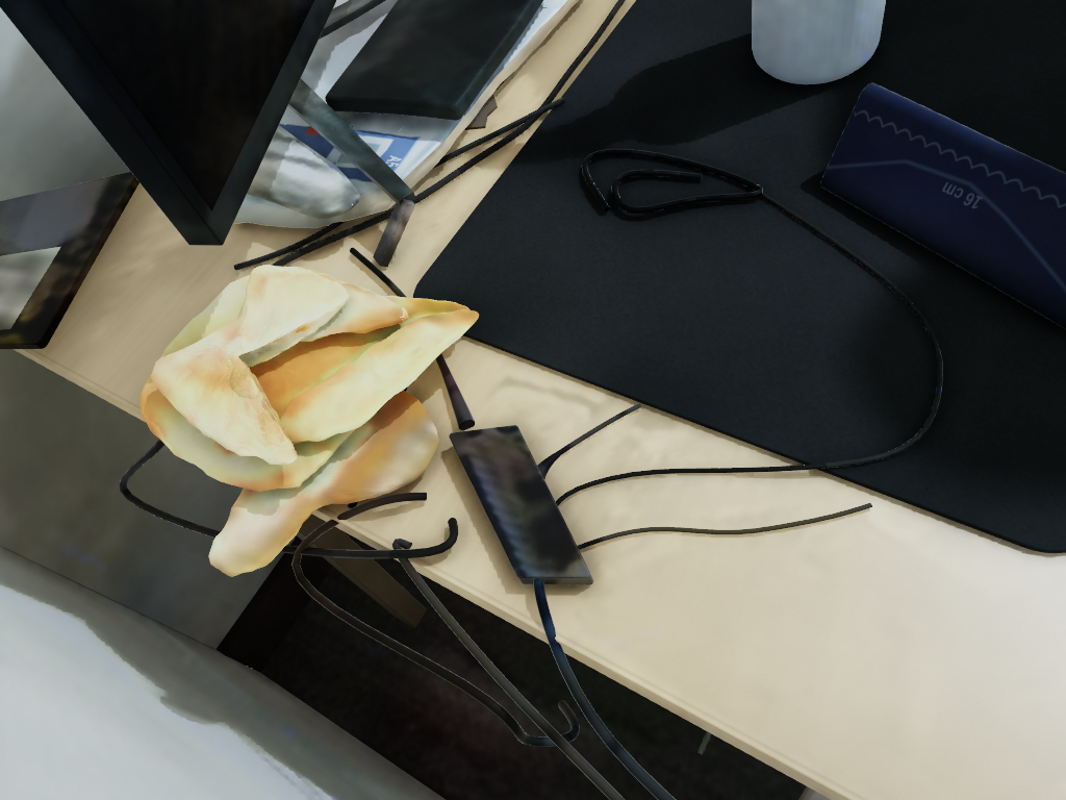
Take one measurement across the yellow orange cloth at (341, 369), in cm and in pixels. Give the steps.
True size: about 18.3 cm
Opposite edges: (184, 460), (457, 303)
Size in pixels = sqrt((457 - 184)^2 + (460 - 303)^2) = 315 px
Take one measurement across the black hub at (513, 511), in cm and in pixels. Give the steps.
True size: about 3.5 cm
Opposite edges: (491, 523), (551, 493)
Size in pixels = sqrt((551 - 491)^2 + (523 - 493)^2) = 67 px
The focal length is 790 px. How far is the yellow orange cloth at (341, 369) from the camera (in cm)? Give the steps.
Distance = focal length * true size / size in pixels = 790 * 18.3 / 315 = 45.9 cm
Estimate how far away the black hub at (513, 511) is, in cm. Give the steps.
Distance = focal length * true size / size in pixels = 790 * 3.5 / 67 = 41.3 cm
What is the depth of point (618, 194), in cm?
52.6
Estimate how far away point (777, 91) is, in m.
0.554
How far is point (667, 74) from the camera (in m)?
0.589
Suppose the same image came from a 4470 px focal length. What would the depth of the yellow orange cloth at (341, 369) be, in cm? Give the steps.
Distance = focal length * true size / size in pixels = 4470 * 18.3 / 315 = 259.7 cm
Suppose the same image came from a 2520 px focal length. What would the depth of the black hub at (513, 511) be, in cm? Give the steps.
Distance = focal length * true size / size in pixels = 2520 * 3.5 / 67 = 131.6 cm
